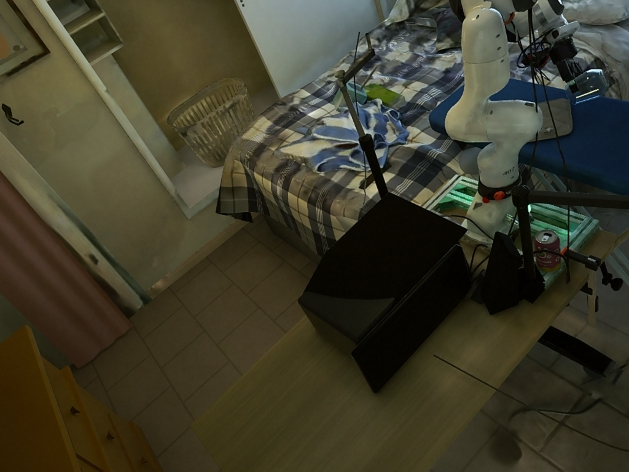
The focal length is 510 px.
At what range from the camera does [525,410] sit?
197.2 centimetres

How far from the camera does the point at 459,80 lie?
2.483 meters

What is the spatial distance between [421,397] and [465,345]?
0.189m

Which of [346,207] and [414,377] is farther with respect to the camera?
[346,207]

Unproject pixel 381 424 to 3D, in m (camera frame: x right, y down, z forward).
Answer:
(0.170, 0.481, 1.299)

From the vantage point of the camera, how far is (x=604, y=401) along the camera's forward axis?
189.5cm

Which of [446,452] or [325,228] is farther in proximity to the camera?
[325,228]

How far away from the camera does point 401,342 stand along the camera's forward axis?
1.341 m

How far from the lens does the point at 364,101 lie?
249.6 cm

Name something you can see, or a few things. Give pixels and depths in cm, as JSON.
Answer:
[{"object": "clear container", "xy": [591, 84], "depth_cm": 152.8}]

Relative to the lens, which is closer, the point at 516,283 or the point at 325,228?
the point at 516,283

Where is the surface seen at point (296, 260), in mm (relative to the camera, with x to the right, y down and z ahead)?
(-105, 146, 3055)

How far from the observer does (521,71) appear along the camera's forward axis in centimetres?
231.8

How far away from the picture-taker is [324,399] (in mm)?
1408

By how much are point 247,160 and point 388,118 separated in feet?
2.497

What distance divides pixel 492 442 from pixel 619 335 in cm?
68.2

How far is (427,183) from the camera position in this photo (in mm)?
2025

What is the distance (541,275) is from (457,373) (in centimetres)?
35.1
